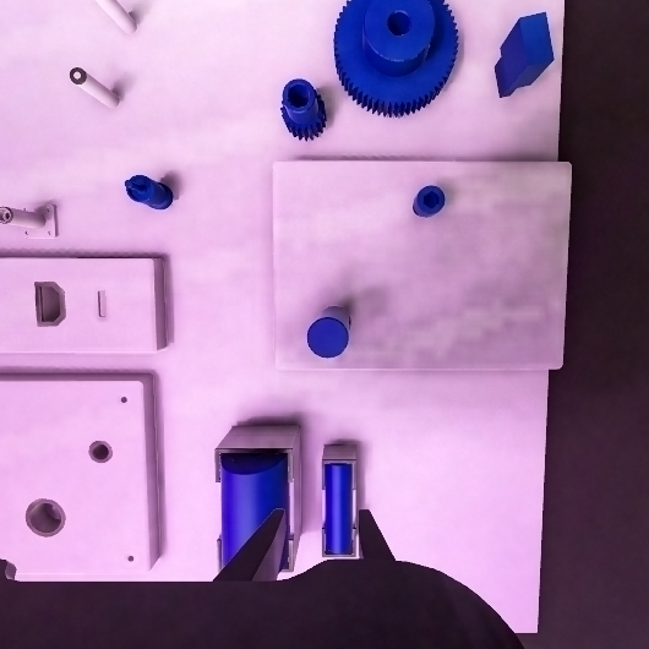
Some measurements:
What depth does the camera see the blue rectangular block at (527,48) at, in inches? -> About 3.7 in from the camera.
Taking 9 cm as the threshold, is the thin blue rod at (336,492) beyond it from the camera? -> Yes.
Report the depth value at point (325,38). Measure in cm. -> Estimated at 12.7 cm.
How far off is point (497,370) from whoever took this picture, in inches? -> That's 5.9 in.
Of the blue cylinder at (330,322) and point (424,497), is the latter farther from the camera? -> Yes.
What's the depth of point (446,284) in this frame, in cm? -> The depth is 13.2 cm.
